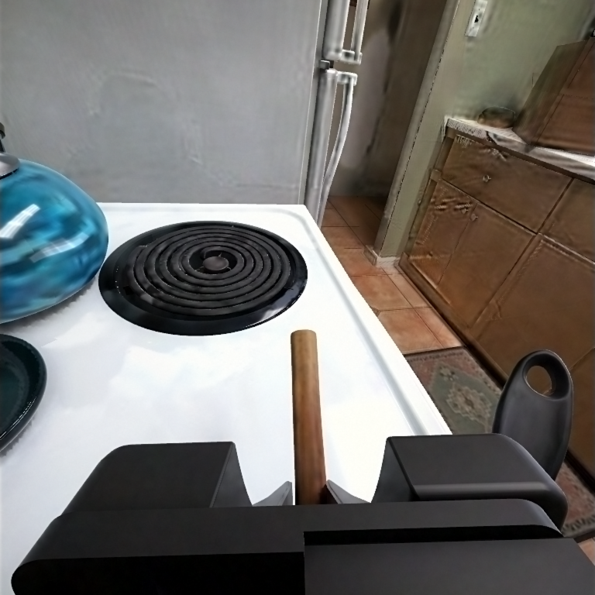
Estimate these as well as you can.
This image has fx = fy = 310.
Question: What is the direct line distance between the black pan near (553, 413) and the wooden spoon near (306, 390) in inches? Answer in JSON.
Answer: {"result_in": 5.2}

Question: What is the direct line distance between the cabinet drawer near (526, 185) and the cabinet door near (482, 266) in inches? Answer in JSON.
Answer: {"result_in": 15.1}

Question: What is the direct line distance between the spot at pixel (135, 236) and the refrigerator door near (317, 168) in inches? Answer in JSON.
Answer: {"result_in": 19.0}

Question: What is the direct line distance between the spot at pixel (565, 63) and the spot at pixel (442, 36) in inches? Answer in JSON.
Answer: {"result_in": 21.8}

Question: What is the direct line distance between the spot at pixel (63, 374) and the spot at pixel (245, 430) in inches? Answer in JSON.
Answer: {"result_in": 6.2}

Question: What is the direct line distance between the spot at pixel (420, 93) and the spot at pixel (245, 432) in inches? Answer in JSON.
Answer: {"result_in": 75.6}

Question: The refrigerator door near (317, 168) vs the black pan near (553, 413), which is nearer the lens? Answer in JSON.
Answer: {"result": "black pan"}

